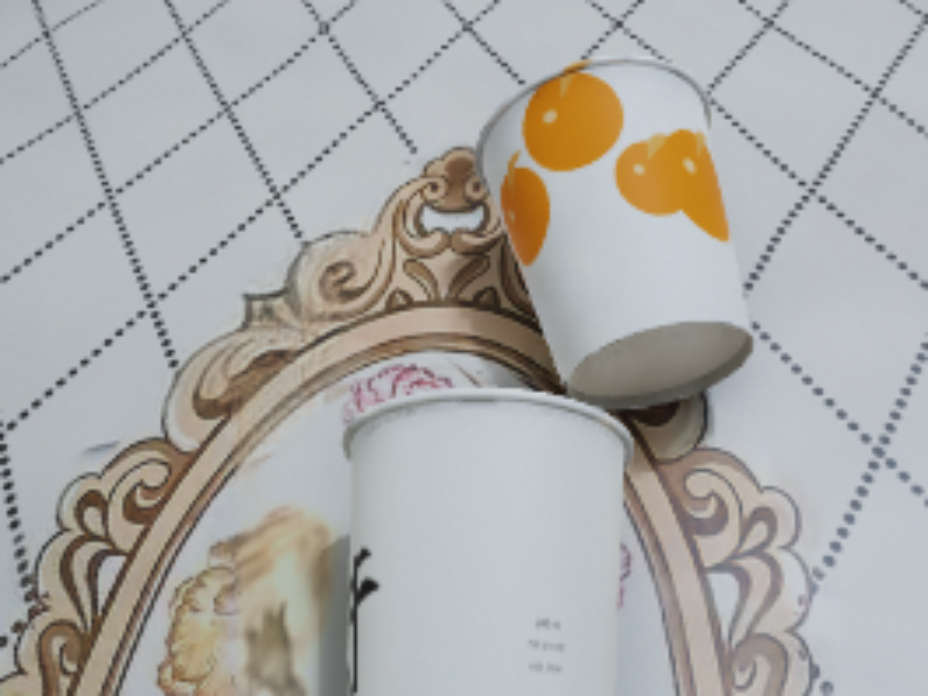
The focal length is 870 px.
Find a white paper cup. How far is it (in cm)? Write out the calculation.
Position in the image: (478, 494)
Edges: (347, 631), (616, 631)
Span in pixels = 616 − 347 = 269 px
Actual span ≈ 5.7 cm
Depth = focal length × actual span ÷ span in pixels = 870 × 5.7 ÷ 269 = 18.4 cm
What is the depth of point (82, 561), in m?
0.250
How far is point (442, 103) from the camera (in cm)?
37.0
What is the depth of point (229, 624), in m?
0.236
